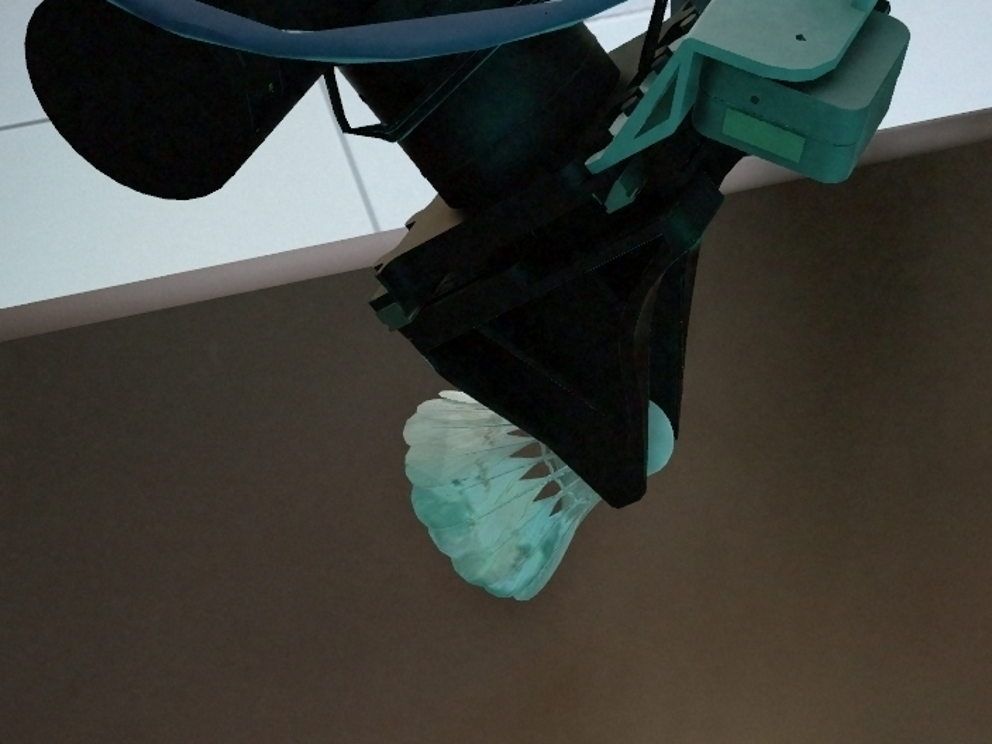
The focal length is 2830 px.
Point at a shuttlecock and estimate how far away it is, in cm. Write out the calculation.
Pixel: (479, 489)
Endpoints: (408, 450), (564, 551)
Apparent span = sqrt((564 - 408)**2 + (551 - 450)**2) = 186 px
True span ~ 5.4 cm
Depth = focal length * true span / apparent span = 2830 * 5.4 / 186 = 82.2 cm
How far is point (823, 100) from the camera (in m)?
0.661
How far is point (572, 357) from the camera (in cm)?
76.4
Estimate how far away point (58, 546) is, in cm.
87.0
